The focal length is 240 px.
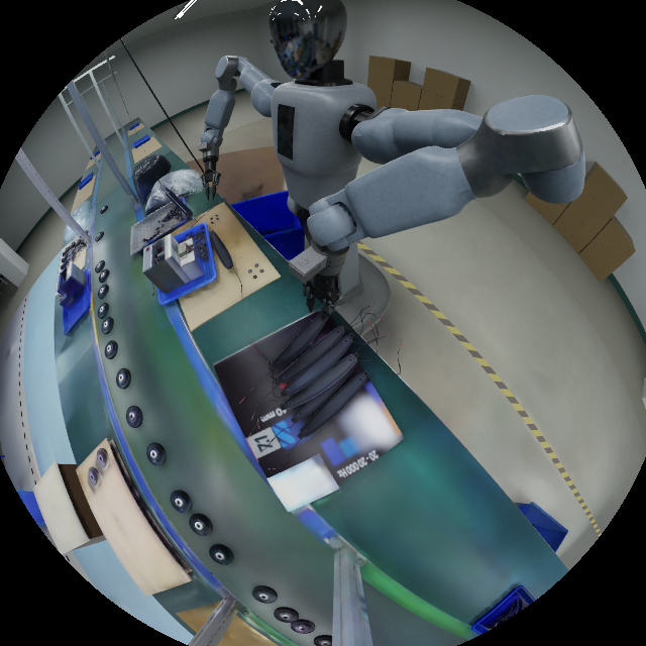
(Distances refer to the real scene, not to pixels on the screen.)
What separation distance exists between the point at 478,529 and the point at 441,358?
3.645ft

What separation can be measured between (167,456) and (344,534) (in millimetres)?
557

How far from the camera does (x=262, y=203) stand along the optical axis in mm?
1647

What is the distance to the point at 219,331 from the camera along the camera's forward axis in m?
0.70

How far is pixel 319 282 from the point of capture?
51.1 centimetres

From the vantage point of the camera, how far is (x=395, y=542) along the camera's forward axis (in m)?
0.44

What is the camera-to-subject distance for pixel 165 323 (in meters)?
0.72

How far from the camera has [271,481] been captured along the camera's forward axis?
52.3cm

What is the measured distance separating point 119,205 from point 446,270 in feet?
8.12

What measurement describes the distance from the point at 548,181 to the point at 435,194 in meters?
0.14

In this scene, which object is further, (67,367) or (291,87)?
(67,367)

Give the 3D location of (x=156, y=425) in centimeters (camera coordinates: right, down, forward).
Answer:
(-51.8, 32.0, 58.0)

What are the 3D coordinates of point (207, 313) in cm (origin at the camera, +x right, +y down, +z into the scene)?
(-37.9, -3.1, 72.7)

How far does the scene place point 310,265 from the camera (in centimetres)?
41.7

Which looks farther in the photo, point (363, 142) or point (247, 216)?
point (247, 216)

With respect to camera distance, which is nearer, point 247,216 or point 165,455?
point 165,455

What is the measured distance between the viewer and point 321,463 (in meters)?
0.54
